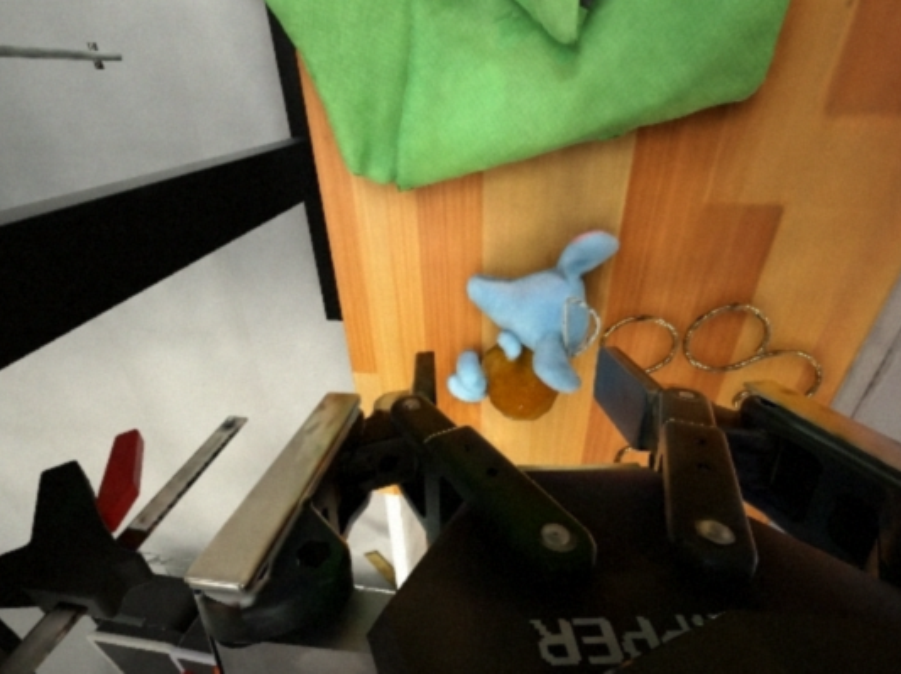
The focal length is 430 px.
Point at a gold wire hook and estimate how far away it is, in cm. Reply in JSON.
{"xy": [815, 362], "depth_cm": 19.7}
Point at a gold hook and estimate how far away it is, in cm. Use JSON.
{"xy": [646, 318], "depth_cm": 20.1}
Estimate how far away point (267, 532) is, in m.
0.07
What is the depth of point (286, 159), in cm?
60.8
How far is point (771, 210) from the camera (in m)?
0.17
